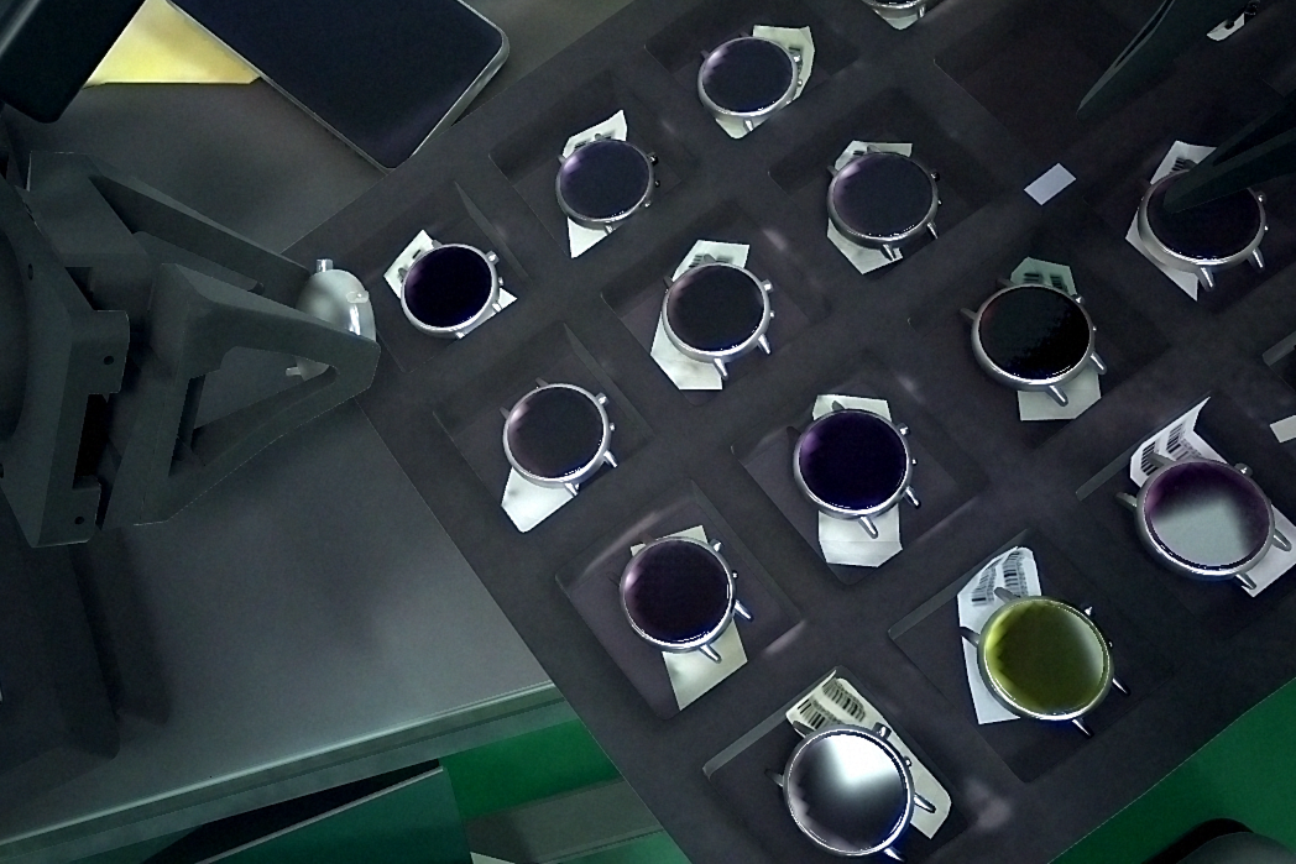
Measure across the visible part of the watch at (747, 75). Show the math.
Actual size ≈ 4.0 cm
Edges: (724, 122), (766, 38)
Size in pixels = √((766 − 724)² + (122 − 38)²) = 94 px
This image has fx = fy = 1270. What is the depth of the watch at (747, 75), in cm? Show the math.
Distance = focal length × actual size / size in pixels = 1270 × 4.0 / 94 = 54.0 cm
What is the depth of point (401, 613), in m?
0.475
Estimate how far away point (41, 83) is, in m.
0.275
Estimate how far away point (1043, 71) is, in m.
0.494
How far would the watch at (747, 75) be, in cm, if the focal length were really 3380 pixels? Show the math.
Distance = focal length × actual size / size in pixels = 3380 × 4.0 / 94 = 143.8 cm
